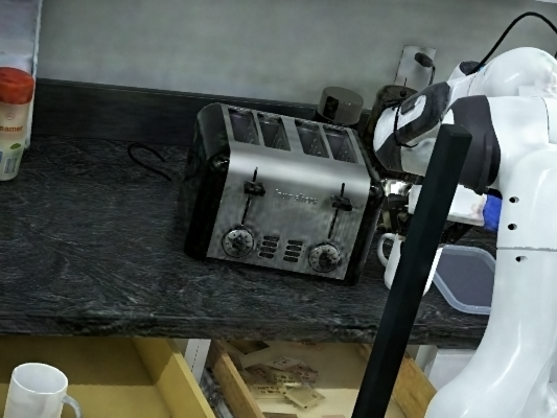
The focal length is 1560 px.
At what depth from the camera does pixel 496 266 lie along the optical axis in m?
1.673

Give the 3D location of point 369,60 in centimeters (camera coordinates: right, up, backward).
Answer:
(17.0, 27.9, -292.2)

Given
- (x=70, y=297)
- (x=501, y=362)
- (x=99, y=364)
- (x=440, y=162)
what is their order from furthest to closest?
(x=99, y=364)
(x=70, y=297)
(x=501, y=362)
(x=440, y=162)

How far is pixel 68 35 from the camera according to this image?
2.684m

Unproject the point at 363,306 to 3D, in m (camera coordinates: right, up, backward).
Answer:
(0.133, -0.153, -2.450)

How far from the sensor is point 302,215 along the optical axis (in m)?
2.429

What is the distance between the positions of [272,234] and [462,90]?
1.937 ft

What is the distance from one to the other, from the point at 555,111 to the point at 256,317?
74.7cm

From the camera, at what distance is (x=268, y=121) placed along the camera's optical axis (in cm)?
257.2

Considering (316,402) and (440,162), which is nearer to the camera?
(440,162)

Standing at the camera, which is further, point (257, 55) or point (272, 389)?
point (257, 55)

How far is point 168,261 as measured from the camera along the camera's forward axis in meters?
2.423

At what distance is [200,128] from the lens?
251.7 cm

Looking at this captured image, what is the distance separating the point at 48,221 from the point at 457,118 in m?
0.918

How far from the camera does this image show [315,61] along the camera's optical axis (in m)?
2.881

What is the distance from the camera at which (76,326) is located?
2.219m

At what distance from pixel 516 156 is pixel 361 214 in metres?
0.760
